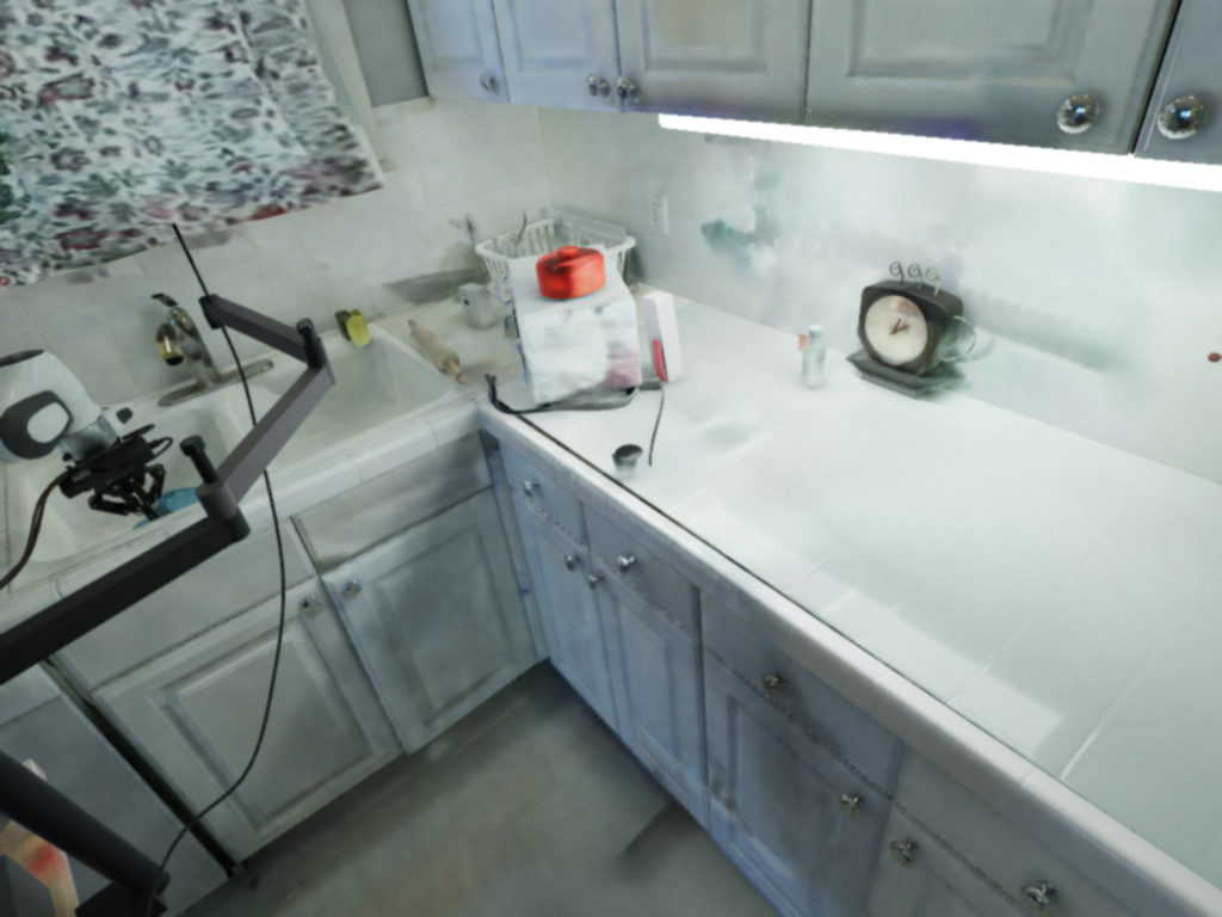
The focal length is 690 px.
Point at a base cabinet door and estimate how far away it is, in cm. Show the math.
Pixel: (419, 613)
Edges: (362, 664), (517, 586)
Span in pixels = √((517 − 362)² + (664 − 586)²) = 174 px
Real span ≈ 38.6 cm
Depth = focal length × real span ÷ span in pixels = 690 × 38.6 ÷ 174 = 153.1 cm
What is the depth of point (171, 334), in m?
1.336
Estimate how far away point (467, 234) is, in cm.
188.7
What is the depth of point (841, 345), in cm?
139.4
